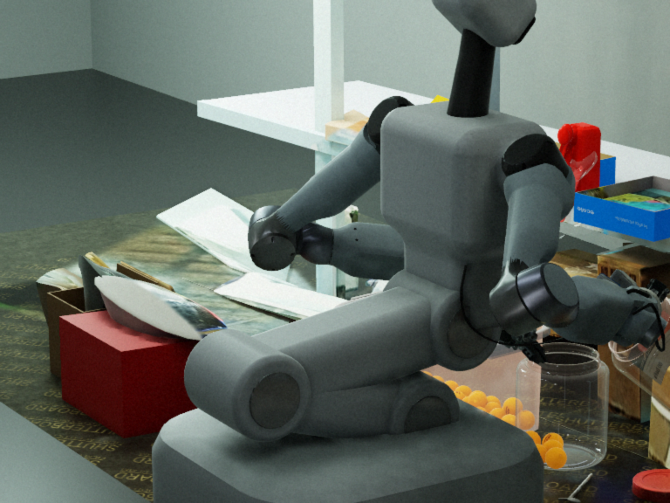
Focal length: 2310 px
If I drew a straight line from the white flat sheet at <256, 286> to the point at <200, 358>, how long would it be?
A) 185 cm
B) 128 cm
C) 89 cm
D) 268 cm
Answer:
A)
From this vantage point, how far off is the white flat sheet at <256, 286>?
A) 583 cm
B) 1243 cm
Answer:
A)
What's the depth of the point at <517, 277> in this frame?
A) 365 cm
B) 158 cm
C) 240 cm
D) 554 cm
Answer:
A)
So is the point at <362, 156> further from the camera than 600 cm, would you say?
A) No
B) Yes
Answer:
A)
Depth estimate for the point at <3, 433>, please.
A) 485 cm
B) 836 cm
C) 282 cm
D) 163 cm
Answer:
A)
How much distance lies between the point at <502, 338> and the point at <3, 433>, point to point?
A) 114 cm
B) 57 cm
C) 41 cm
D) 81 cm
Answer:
A)
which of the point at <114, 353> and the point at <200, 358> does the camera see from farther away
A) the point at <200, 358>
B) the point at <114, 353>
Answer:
B)
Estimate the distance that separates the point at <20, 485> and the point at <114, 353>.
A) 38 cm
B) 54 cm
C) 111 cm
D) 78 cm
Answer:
A)
